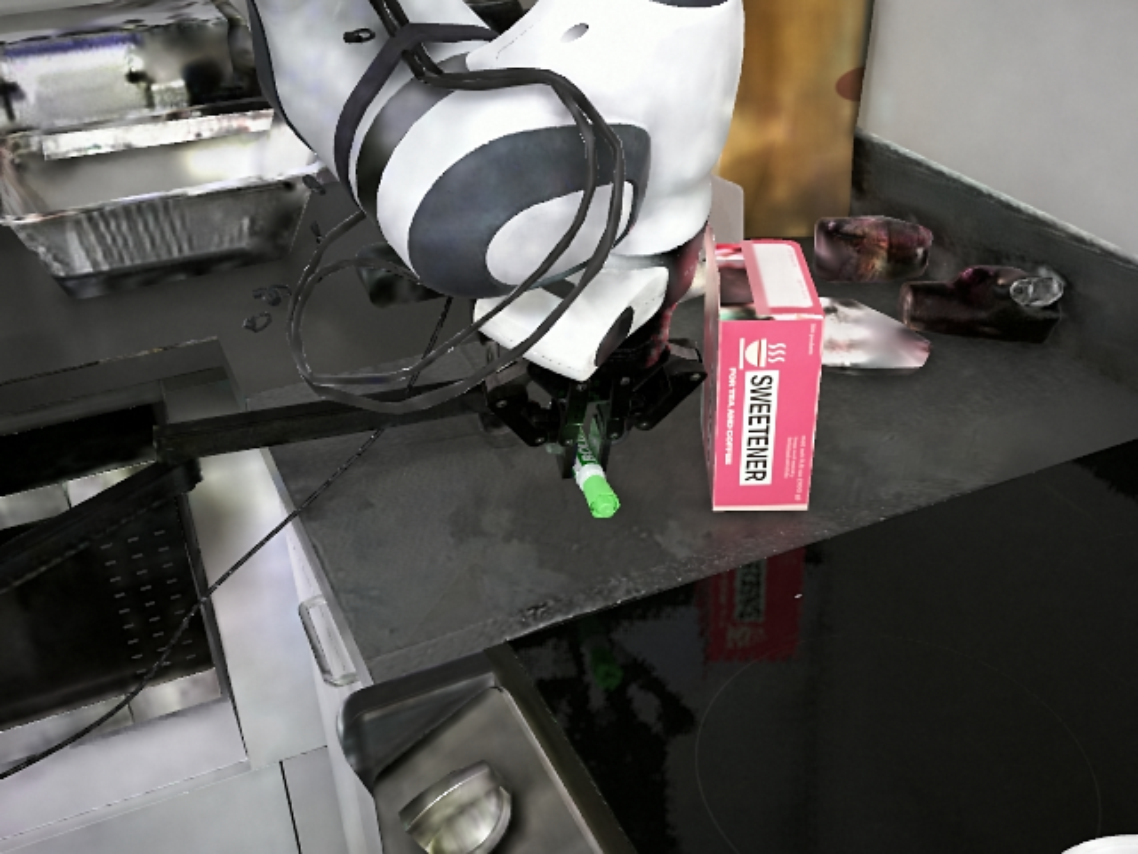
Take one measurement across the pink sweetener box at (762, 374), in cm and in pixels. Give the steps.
Real size: about 19.0 cm
Opposite edges: (759, 510), (765, 240)
Apparent size = sqrt((765 - 759)^2 + (510 - 240)^2) = 270 px
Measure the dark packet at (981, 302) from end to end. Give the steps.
Real size: about 13.2 cm
Opposite edges: (899, 296), (1059, 309)
Apparent size = sqrt((1059 - 899)^2 + (309 - 296)^2) = 161 px
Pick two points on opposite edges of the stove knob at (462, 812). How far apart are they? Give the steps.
Real size: about 4.3 cm
Opposite edges: (434, 784), (494, 844)
Apparent size = sqrt((494 - 434)^2 + (844 - 784)^2) = 85 px
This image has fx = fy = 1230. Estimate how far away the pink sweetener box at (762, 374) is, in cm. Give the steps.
Depth = focal length * real size / apparent size = 1230 * 19.0 / 270 = 86.6 cm
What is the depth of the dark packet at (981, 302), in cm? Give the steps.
Depth = focal length * real size / apparent size = 1230 * 13.2 / 161 = 100.8 cm
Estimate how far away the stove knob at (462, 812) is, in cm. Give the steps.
Depth = focal length * real size / apparent size = 1230 * 4.3 / 85 = 62.2 cm
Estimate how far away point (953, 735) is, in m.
0.664
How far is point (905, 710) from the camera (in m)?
0.681
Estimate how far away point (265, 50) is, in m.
0.542
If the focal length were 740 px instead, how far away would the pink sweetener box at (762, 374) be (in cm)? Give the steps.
Depth = focal length * real size / apparent size = 740 * 19.0 / 270 = 52.1 cm
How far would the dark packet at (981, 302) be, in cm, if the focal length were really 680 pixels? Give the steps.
Depth = focal length * real size / apparent size = 680 * 13.2 / 161 = 55.8 cm
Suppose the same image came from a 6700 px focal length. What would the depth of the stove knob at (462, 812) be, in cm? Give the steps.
Depth = focal length * real size / apparent size = 6700 * 4.3 / 85 = 338.9 cm
